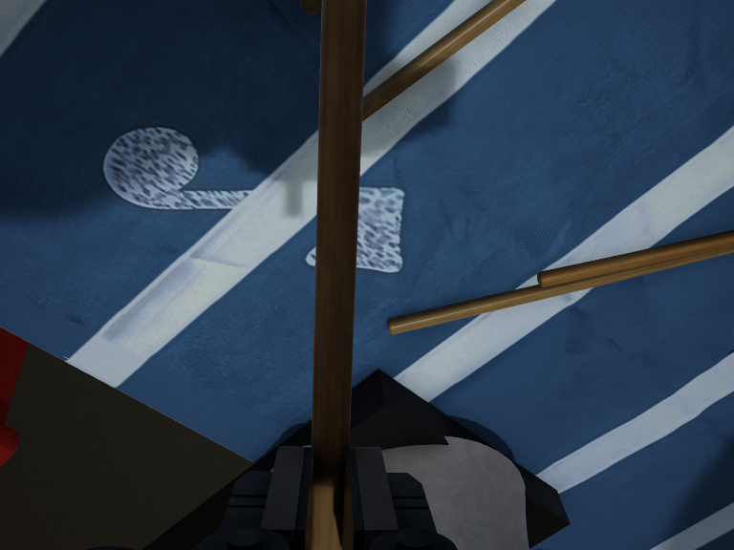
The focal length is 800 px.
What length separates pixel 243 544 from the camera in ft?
0.353

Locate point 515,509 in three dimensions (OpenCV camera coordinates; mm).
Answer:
(80, 126, 433)

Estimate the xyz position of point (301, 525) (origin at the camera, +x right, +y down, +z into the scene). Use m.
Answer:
(-0.010, 0.037, 0.119)

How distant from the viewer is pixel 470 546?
39.2cm

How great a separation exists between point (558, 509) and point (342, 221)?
1.337 ft

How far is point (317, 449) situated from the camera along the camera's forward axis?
148mm

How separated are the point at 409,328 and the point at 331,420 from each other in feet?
0.828

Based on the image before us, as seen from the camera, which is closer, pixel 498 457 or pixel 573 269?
pixel 573 269

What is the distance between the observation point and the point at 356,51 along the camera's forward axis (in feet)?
0.406

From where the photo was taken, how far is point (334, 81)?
125mm

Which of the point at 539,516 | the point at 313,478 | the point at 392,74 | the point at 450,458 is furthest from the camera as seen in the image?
the point at 539,516

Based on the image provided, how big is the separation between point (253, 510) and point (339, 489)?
23 mm

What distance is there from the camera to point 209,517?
0.455 m

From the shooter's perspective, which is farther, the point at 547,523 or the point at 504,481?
the point at 547,523

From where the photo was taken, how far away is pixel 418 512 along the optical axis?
134 millimetres

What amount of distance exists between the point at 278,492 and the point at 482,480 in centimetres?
31.1

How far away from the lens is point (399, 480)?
0.480 feet
